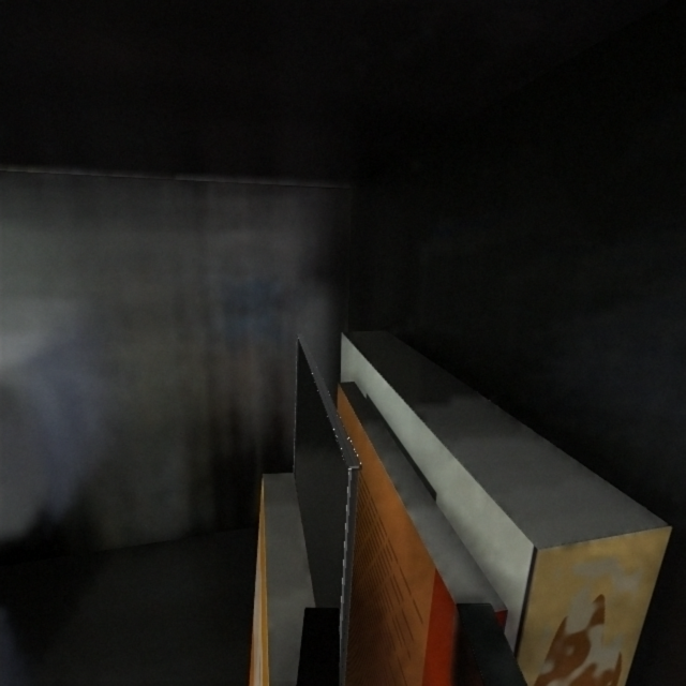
lateral correction for the spot at 259,293:
Left
the spot at 239,345 offset left or right of the fingertips:
0.107 m left
lateral correction for the spot at 256,362:
0.093 m left
Up or down in image to aim the jaws at the spot at 259,293:
Up
up-down alignment to the spot at 239,345, tool frame:
0.006 m up
